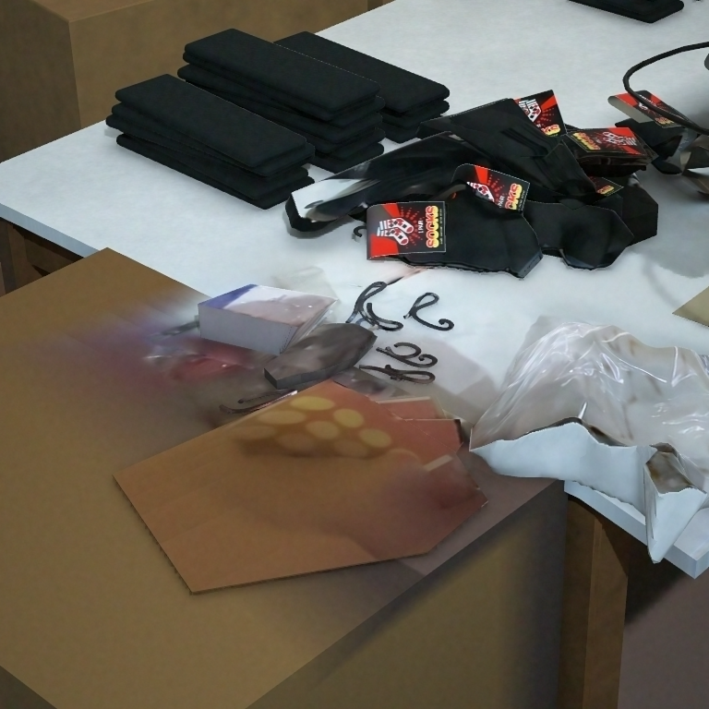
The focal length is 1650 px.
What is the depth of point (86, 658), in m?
1.195
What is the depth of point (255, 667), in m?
1.182
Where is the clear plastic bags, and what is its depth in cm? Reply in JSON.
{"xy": [626, 422], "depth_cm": 136.7}
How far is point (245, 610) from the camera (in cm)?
123.5
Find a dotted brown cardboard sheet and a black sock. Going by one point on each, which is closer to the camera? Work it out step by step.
Dotted brown cardboard sheet: pixel (228, 491), depth: about 135.3 cm
Black sock: pixel (348, 196), depth: about 171.0 cm
Compare the depths: 135.3 < 171.0
Answer: dotted brown cardboard sheet
